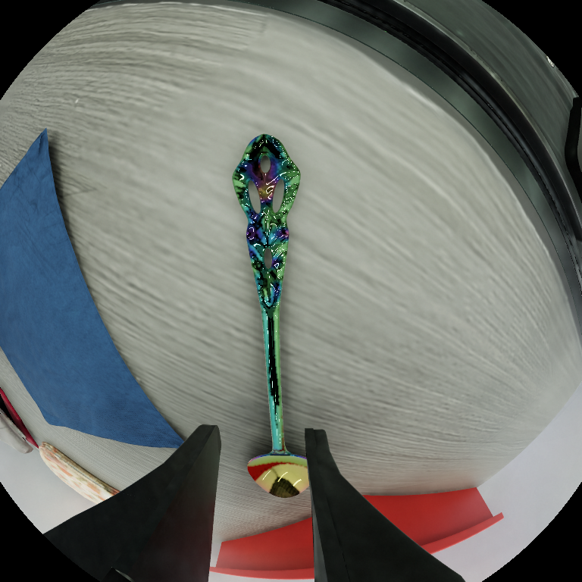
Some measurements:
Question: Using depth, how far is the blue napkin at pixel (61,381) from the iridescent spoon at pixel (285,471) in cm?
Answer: 17.5

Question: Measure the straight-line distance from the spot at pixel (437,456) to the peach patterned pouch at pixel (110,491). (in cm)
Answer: 41.0

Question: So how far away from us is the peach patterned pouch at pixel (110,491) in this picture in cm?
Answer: 18.4

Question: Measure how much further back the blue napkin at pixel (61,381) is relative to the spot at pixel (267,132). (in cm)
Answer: 4.3

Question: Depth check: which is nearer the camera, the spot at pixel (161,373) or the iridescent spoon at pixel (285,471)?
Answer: spot at pixel (161,373)

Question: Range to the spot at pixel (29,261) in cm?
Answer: 7.7

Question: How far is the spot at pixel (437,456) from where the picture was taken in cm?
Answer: 13.6

